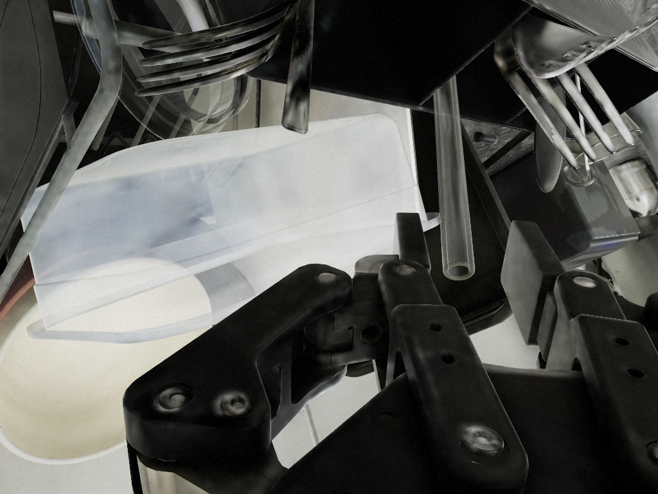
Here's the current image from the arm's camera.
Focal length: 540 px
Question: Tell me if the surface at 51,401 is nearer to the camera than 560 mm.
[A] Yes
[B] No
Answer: [A]

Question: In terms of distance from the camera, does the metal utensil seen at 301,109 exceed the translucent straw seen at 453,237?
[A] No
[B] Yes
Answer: [A]

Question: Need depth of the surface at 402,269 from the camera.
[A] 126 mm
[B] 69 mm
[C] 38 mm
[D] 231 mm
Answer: [A]

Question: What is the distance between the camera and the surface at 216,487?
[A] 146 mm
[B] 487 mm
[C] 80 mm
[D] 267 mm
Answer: [C]

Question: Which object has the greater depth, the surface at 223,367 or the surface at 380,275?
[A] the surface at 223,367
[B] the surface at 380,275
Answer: [B]

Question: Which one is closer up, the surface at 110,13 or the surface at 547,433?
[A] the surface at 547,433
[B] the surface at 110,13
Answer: [A]

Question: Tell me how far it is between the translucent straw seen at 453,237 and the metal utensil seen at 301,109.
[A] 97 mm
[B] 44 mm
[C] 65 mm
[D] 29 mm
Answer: [C]

